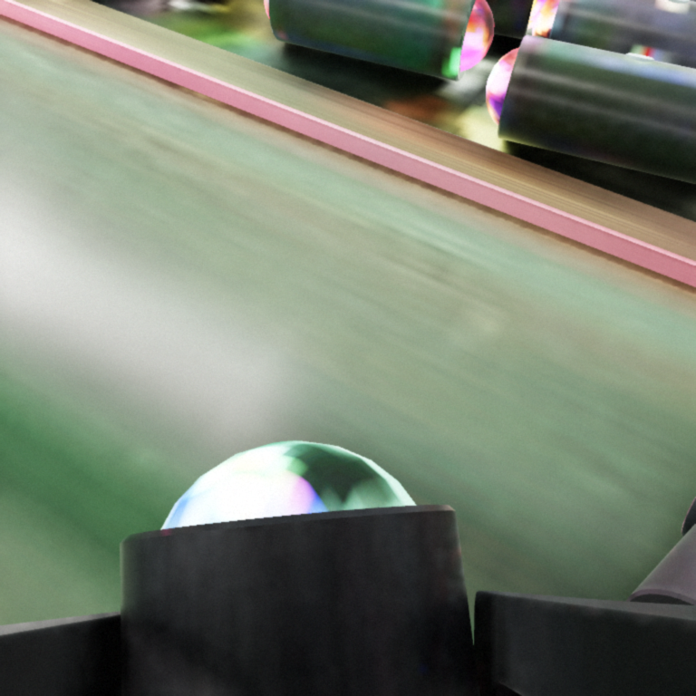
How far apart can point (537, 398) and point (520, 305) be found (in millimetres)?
42

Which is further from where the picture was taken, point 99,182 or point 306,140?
point 306,140

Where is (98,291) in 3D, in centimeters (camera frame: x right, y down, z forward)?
(-9.1, -2.1, 26.6)

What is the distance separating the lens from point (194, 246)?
0.929 feet

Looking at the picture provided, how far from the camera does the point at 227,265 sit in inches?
10.90

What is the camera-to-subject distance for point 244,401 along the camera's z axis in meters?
0.237

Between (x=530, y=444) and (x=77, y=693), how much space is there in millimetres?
177

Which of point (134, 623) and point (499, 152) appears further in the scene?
point (499, 152)

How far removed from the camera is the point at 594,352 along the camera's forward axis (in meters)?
0.257

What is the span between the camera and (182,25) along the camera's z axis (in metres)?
0.389

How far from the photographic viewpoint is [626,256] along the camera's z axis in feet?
0.940

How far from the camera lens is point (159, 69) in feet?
1.167

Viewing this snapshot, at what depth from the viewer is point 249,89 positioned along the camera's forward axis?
0.339 m

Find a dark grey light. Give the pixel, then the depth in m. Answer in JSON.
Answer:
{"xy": [619, 101], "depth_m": 0.292}

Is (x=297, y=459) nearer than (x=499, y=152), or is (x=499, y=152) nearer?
(x=297, y=459)

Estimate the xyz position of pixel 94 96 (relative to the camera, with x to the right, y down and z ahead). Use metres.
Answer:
(-0.120, -0.119, 0.346)

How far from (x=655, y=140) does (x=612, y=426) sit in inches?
5.08

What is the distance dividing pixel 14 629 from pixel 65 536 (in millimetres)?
148
